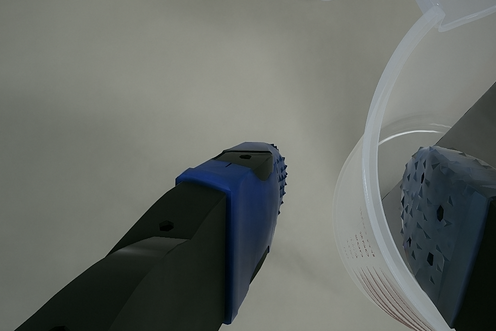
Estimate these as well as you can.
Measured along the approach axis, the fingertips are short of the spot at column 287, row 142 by 7cm.
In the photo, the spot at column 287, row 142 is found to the left of the gripper.
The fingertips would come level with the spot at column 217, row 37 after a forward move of 9cm.
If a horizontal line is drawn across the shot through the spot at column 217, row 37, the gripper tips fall below it.
